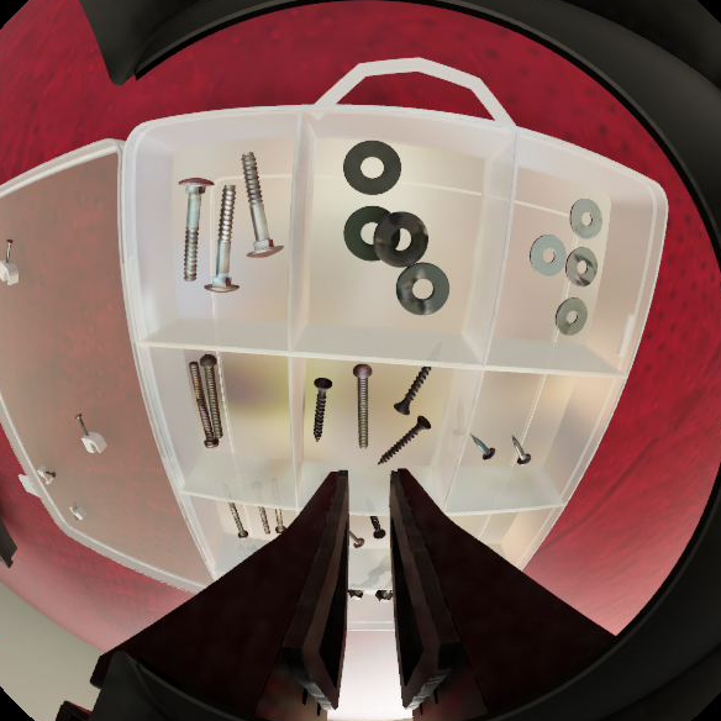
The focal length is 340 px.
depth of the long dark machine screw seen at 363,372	4 inches
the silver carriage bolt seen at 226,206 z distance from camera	3 inches
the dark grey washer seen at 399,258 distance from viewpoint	4 inches
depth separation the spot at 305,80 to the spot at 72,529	4 inches
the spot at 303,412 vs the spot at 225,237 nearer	The spot at 225,237
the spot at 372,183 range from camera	3 inches
